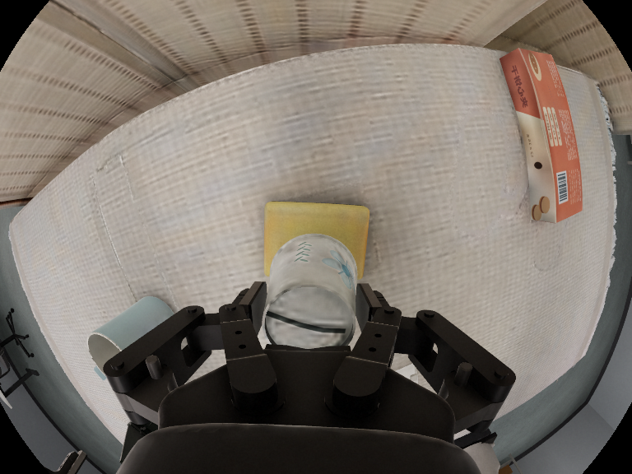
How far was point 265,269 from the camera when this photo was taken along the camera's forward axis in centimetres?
23.5

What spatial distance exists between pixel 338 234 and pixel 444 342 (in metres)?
0.154

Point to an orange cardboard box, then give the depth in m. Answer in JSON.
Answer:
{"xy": [545, 111], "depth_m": 0.178}

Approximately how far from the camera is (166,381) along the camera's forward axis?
0.062 m

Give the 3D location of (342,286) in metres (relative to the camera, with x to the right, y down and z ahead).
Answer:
(0.014, 0.027, 0.130)

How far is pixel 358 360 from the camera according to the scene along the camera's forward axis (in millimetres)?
62

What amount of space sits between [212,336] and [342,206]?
0.163 meters

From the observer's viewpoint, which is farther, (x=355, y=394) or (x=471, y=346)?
(x=471, y=346)

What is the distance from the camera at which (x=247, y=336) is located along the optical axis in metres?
0.076

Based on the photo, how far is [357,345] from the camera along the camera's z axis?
2.89 inches

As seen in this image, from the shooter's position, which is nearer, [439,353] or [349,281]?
[439,353]

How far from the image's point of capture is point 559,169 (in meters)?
0.191

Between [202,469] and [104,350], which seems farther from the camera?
[104,350]

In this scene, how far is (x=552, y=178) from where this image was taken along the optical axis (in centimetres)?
19.6

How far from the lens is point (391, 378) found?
0.064 meters

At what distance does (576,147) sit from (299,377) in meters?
0.418

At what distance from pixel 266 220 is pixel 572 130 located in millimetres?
422

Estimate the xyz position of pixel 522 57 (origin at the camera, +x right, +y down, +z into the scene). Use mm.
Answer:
(252, -220, 165)
